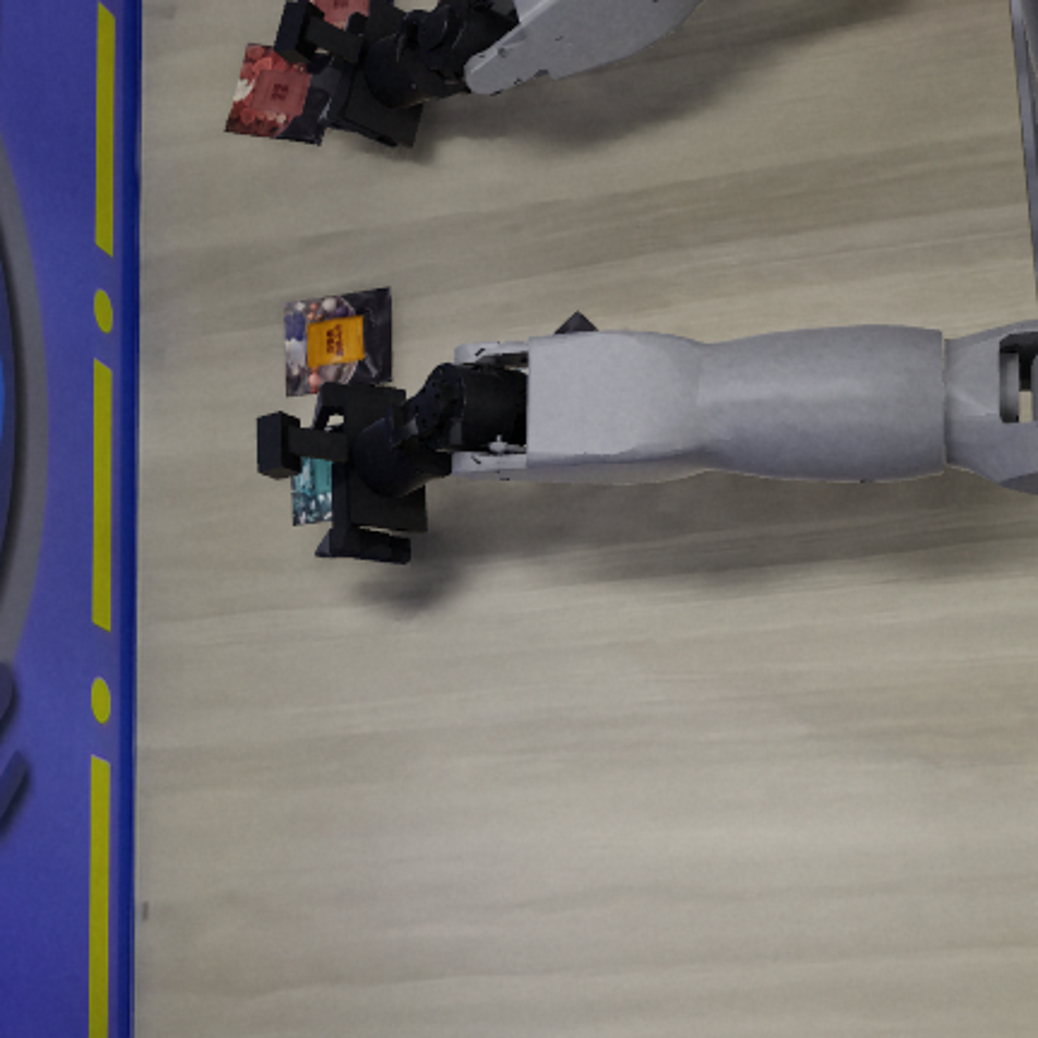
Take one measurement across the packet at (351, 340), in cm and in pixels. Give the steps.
Physical size ≈ 9.0 cm
Endpoints: (286, 350), (391, 334)
Size in pixels = sqrt((391 - 286)^2 + (350 - 334)^2) = 106 px
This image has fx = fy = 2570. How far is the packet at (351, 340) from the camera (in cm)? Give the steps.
Depth = focal length * physical size / size in pixels = 2570 * 9.0 / 106 = 218.2 cm
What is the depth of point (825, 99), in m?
1.975
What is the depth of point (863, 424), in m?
1.674
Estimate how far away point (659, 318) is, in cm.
197.9
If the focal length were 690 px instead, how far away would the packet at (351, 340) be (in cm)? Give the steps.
Depth = focal length * physical size / size in pixels = 690 * 9.0 / 106 = 58.6 cm
